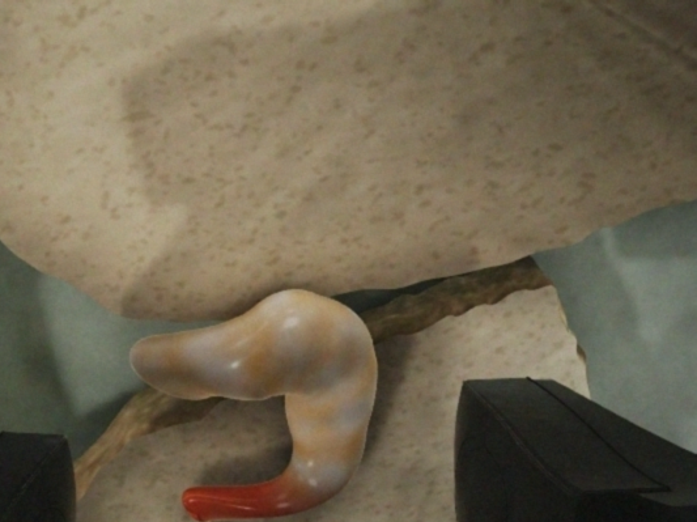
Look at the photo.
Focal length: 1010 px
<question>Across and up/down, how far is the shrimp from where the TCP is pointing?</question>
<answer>6 mm to the right and 15 mm up.</answer>
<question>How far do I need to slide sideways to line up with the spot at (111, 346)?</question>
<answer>Looks like 33 mm to the left.</answer>
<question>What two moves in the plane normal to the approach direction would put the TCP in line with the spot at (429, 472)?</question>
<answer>Needs 29 mm to the right and 21 mm down to point at the spot at (429, 472).</answer>
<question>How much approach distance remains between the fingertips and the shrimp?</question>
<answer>11 mm along the approach axis.</answer>
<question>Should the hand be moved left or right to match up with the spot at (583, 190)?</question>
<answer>I'm going with right.</answer>
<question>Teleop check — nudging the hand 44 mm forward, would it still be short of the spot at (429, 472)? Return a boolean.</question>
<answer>False</answer>
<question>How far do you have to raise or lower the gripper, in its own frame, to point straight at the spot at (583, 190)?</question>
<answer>In the gripper frame, the vertical correction needed to align with the spot at (583, 190) is 37 mm up.</answer>
